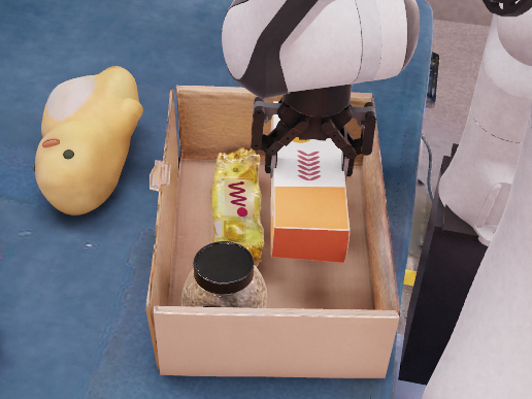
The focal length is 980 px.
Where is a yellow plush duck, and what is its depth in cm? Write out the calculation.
Location: (92, 158)
Endpoints: (42, 122), (127, 152)
Apparent size = sqrt((127 - 42)^2 + (152 - 122)^2) = 90 px
True size: about 11.3 cm
Depth = focal length * true size / apparent size = 980 * 11.3 / 90 = 123.0 cm
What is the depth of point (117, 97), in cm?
123.8
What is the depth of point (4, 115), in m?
1.343
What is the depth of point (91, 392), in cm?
104.6
